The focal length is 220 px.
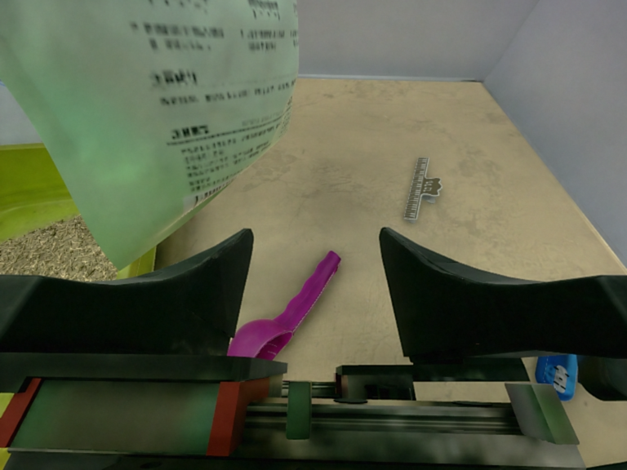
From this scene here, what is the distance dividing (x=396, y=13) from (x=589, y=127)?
0.430 m

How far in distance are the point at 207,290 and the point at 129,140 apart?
0.083m

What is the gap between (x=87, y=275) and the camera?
272 mm

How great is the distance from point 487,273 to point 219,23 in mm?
150

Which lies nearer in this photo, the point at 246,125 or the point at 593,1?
the point at 246,125

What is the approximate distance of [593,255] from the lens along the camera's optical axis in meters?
0.341

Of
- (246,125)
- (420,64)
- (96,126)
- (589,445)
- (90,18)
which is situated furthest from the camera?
(420,64)

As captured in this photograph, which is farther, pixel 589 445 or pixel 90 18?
pixel 589 445

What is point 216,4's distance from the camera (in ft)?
0.314

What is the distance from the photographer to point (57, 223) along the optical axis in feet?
1.000

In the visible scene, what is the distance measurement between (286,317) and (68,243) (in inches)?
12.14

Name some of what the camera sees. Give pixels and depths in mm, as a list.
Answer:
- purple scoop [260, 343]: 206 mm
- clip [422, 192]: 364 mm

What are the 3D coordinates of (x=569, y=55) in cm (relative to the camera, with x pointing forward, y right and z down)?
(42.4, 48.9, -34.4)

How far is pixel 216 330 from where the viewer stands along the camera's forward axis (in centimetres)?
10.7

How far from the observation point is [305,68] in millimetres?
546

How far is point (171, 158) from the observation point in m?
0.120

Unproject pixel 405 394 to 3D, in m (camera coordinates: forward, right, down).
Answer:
(0.061, 0.025, 0.044)

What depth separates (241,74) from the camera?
11.9cm
